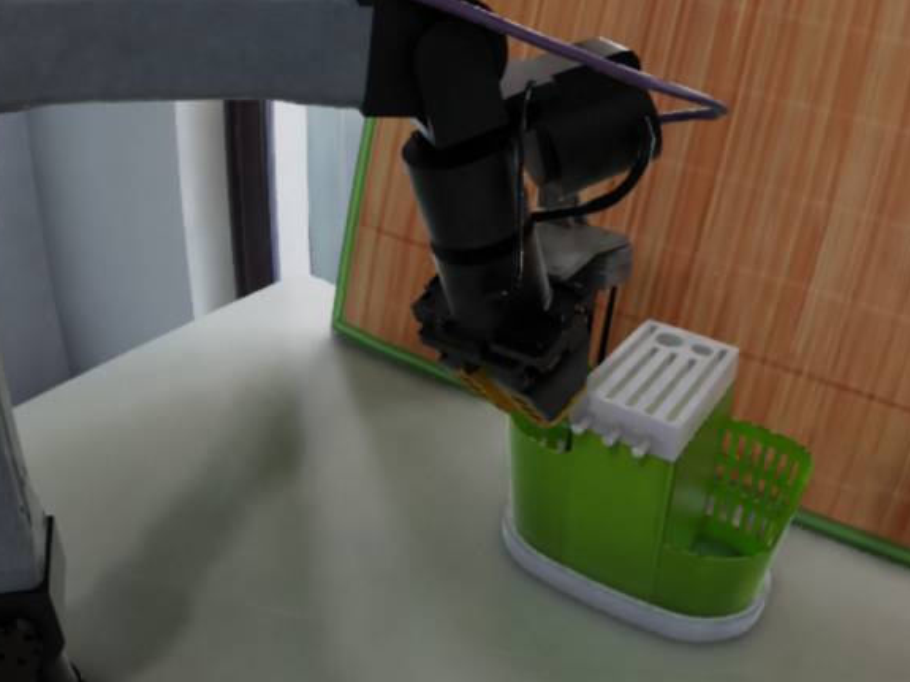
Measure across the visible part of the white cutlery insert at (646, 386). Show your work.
Physical size ≈ 8.2 cm
Edge pixels: (598, 367), (710, 412)
Size in the image = √((710 - 598)² + (412 - 367)²) = 121 px
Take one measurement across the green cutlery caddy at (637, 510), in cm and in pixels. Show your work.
Physical size ≈ 22.6 cm
Edge pixels: (515, 529), (806, 486)
Size in the image = √((806 - 515)² + (529 - 486)²) = 294 px
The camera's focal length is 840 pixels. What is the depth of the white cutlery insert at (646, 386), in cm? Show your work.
Distance from the camera = focal length · physical size / size in the image = 840 · 8.2 / 121 = 56.9 cm
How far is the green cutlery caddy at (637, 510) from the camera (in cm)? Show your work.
Distance from the camera = focal length · physical size / size in the image = 840 · 22.6 / 294 = 64.6 cm
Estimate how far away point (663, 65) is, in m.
0.724
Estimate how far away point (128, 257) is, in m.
1.358
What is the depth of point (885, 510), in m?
0.670
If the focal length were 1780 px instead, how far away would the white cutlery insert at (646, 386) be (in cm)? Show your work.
Distance from the camera = focal length · physical size / size in the image = 1780 · 8.2 / 121 = 120.6 cm
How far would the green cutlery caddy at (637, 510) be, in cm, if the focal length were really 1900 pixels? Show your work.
Distance from the camera = focal length · physical size / size in the image = 1900 · 22.6 / 294 = 146.1 cm
